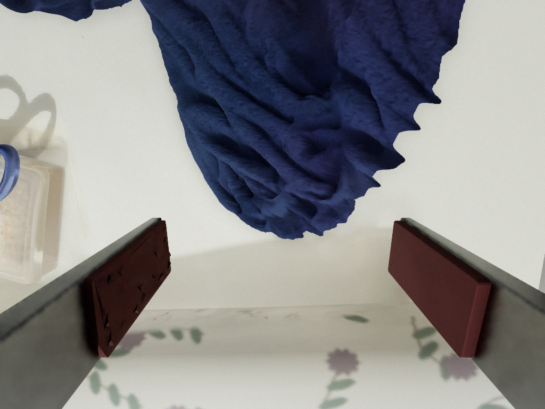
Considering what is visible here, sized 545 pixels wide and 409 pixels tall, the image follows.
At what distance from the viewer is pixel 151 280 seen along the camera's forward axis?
0.088 meters

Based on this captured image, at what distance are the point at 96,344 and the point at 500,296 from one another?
0.090m

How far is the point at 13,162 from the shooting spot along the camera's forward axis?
0.226 meters

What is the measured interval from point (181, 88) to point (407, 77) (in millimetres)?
192

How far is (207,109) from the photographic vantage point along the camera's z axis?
0.743 feet

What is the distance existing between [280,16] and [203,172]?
0.471 ft

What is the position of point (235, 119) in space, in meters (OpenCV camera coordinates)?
(-0.031, -0.071, 0.222)

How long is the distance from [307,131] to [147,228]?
0.163 meters

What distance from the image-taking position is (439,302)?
72 mm

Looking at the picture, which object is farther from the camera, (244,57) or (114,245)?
(244,57)

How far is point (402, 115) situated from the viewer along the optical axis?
21.8 centimetres

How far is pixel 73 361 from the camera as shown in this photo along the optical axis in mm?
56

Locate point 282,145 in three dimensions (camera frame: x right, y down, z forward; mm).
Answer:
(8, -50, 224)

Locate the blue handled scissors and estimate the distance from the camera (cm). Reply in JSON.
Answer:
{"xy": [12, 154], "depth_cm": 22.5}

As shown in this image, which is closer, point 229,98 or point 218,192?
point 229,98

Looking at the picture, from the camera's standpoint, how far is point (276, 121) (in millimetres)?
218

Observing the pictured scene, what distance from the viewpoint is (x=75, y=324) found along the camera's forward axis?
2.24 inches

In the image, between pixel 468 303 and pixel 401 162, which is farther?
pixel 401 162
